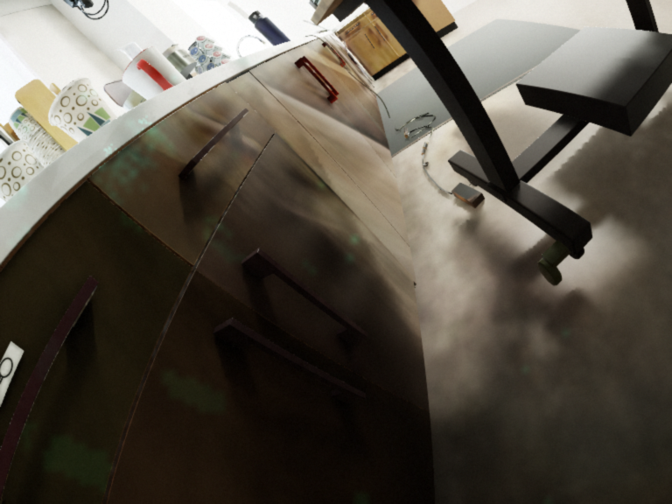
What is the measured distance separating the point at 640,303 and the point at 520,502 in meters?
0.507

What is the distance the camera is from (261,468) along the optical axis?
25.0cm

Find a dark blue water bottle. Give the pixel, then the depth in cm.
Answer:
[276,34], 129.6 cm

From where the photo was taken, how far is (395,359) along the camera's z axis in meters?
0.573

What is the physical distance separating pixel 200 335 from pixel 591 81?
1035 millimetres

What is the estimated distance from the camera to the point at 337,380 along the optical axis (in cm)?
35.9

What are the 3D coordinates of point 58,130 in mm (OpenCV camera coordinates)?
(-715, -312, 527)

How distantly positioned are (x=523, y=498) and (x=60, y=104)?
40.90 inches

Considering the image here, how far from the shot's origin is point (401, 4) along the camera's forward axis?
451mm

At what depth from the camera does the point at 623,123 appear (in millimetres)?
478

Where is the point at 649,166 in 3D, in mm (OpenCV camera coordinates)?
(955, -260, 571)

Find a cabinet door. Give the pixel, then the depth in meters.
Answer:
[359, 286], 0.591 meters

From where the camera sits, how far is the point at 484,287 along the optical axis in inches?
32.30

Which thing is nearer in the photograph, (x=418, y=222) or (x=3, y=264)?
(x=3, y=264)

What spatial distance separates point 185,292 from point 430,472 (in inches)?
21.35

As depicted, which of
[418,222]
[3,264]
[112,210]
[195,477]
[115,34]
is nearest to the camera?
[3,264]

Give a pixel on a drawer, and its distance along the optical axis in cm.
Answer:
(184, 195), 34.1 cm

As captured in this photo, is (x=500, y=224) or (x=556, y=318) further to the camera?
(x=500, y=224)

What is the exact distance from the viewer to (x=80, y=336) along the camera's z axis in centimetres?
18.1

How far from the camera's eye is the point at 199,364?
263 mm
